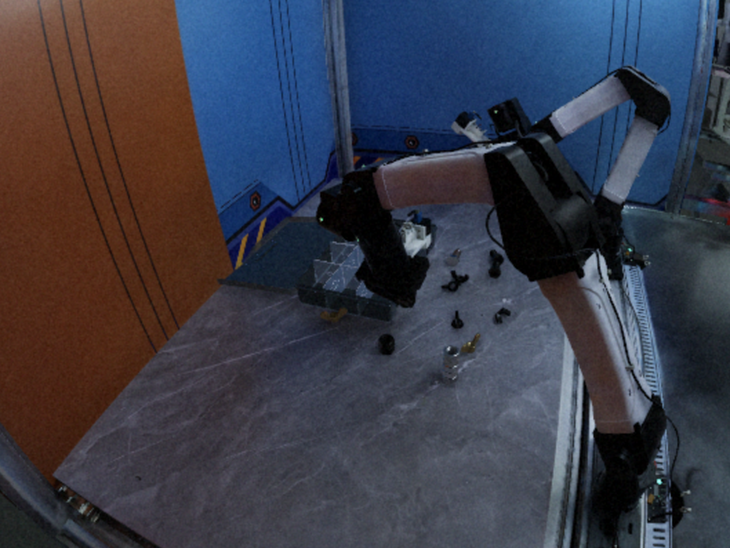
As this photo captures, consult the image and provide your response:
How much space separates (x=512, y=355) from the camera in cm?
72.4

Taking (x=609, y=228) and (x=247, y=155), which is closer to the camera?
(x=609, y=228)

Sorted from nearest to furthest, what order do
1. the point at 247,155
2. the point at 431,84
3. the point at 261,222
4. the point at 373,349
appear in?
the point at 373,349 → the point at 247,155 → the point at 261,222 → the point at 431,84

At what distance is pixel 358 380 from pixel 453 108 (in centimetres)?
84.7

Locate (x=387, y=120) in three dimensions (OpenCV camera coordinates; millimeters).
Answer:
(64, -455, 1304)

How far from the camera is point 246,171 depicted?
38.75 inches

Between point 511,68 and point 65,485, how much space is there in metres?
1.326

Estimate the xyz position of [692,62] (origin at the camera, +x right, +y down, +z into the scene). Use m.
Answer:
(0.830, -0.552, 0.871)

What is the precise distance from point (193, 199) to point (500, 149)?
639 mm

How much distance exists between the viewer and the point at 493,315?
0.811 meters

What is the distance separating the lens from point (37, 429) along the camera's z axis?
0.535 meters

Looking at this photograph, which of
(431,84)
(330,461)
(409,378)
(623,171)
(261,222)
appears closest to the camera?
(330,461)

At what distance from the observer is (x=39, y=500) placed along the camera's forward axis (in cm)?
50.4

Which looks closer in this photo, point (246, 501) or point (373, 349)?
point (246, 501)

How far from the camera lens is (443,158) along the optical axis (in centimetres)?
46.8

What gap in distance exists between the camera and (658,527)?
1.433ft

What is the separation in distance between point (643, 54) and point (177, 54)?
1074mm

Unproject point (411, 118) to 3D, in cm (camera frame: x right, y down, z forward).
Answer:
(13.4, -45.4, 127.0)

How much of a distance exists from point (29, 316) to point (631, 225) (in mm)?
1299

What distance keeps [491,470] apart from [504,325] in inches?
11.83

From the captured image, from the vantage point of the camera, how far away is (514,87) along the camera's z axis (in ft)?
3.637

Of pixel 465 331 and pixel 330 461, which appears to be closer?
pixel 330 461

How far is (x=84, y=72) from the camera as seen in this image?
54.3 centimetres
